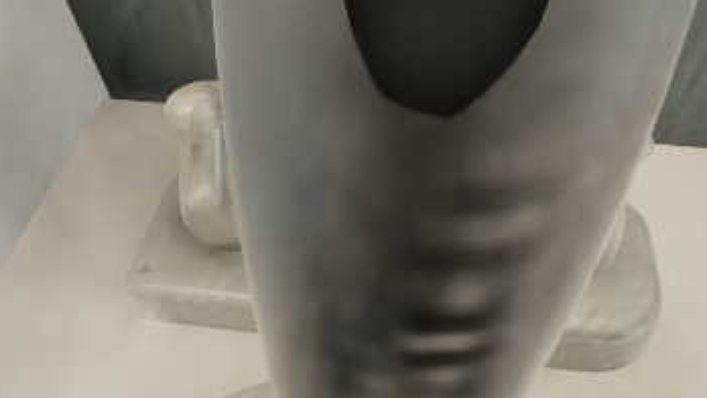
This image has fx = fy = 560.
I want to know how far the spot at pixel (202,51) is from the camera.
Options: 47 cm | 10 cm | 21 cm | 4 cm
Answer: 21 cm
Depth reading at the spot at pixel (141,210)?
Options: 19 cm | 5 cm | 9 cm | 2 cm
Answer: 19 cm
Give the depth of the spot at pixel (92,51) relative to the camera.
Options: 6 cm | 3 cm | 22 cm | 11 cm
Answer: 22 cm
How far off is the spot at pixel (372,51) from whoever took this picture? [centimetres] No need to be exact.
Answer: 4 cm
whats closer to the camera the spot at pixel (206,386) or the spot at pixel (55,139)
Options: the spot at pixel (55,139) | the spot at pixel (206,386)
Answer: the spot at pixel (206,386)
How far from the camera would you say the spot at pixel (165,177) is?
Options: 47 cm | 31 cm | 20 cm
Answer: 20 cm
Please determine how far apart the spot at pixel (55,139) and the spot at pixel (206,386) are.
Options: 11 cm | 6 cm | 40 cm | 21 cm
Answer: 11 cm
